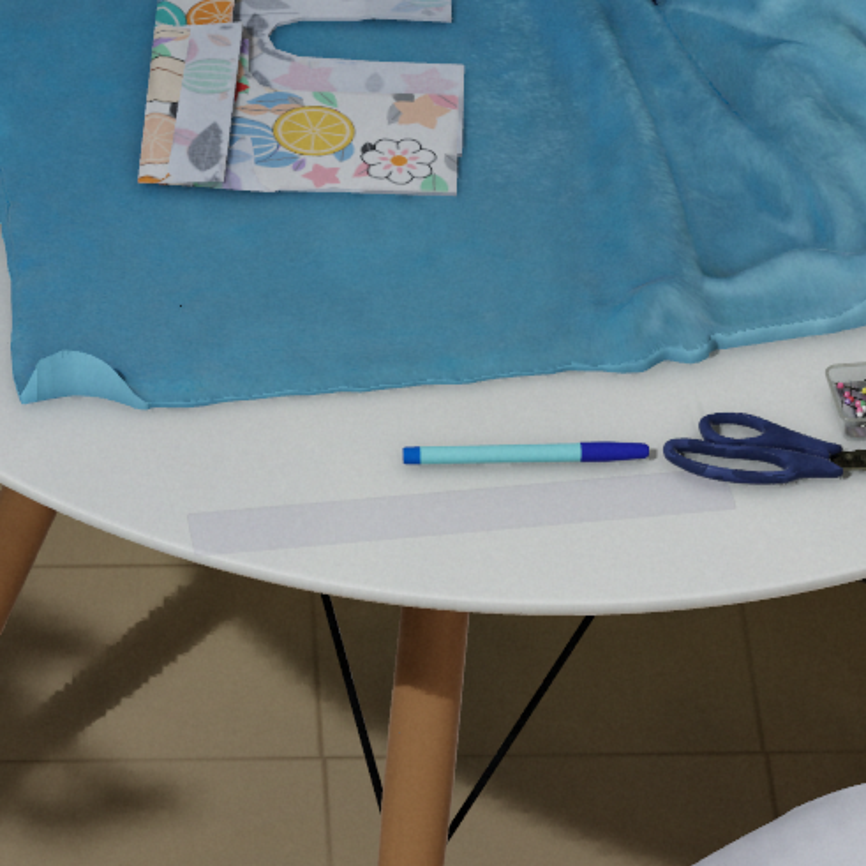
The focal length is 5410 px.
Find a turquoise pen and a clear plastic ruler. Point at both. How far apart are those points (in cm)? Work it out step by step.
Turquoise pen: pixel (501, 450), depth: about 308.5 cm
Clear plastic ruler: pixel (448, 514), depth: about 305.1 cm
Offset across the image: about 4.6 cm
Depth offset = 308.5 - 305.1 = 3.4 cm
Distance = sqrt(offset across the image^2 + depth offset^2) = sqrt(4.6^2 + 3.4^2) = 5.7 cm
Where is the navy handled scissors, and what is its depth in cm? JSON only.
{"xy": [815, 452], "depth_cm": 310.2}
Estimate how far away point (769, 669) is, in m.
4.16
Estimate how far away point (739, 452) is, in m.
3.10
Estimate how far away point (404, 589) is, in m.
3.00
